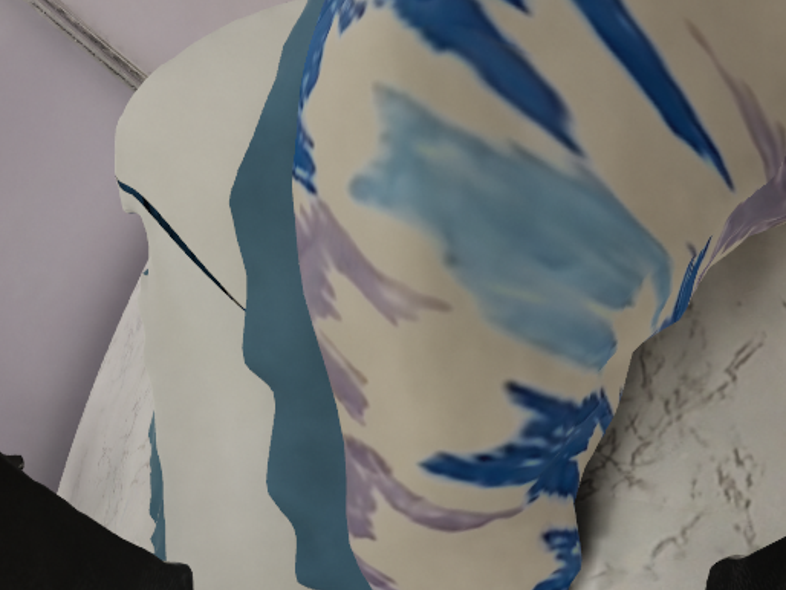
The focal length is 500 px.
Looking down from my wrist, is the point at (x=716, y=554) off to my left? (yes/no)
=> No.
Tell me the horizontal and vertical moves to align the end effector with the point at (x=465, y=236). Tell me briefly.
=> Move the gripper 0.4 centimeters to the right and 5.6 centimeters up.
In the wrist-mounted camera's picture, how far above or below the tool's aim does the point at (x=783, y=199) appear? Tell me briefly.
=> Should be 6.6 centimeters up.
